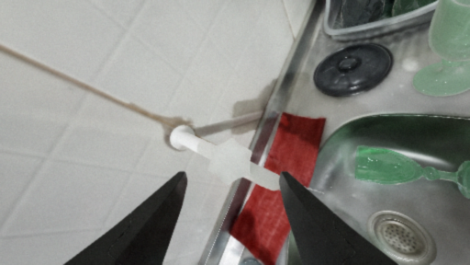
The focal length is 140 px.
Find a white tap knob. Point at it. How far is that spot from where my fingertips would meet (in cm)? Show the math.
Where the fingertips would meet: pixel (233, 177), depth ≈ 9.7 cm
White tap knob: pixel (226, 162), depth ≈ 8.7 cm
Forward = object depth − fingertip depth = 8.7 − 9.7 = -1.0 cm
Right of the fingertips ≈ -0.4 cm
Down from the fingertips ≈ -1.2 cm
Distance = √(forward² + right² + down²) = √((-1.0)² + (-0.4)² + (-1.2)²) = 1.6 cm
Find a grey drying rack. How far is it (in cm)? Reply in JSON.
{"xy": [412, 17], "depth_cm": 26.6}
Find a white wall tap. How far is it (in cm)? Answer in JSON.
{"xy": [186, 140], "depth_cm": 18.9}
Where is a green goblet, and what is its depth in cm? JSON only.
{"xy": [390, 167], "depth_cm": 27.2}
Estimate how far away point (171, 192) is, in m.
0.074
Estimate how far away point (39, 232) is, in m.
0.135
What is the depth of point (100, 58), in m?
0.139
